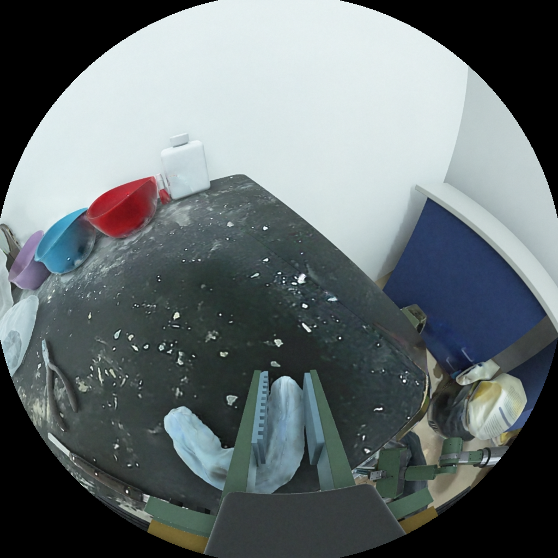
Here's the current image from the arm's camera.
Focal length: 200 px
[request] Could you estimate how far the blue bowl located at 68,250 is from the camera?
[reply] Approximately 16.5cm.
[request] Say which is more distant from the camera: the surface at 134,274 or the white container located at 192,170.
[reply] The white container located at 192,170.
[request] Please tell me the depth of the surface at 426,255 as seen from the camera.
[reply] Approximately 85.6cm.
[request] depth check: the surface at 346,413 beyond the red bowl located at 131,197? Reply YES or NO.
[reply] NO.
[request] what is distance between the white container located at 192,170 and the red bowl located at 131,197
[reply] Approximately 13.6cm.
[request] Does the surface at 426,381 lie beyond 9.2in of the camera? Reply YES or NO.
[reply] NO.
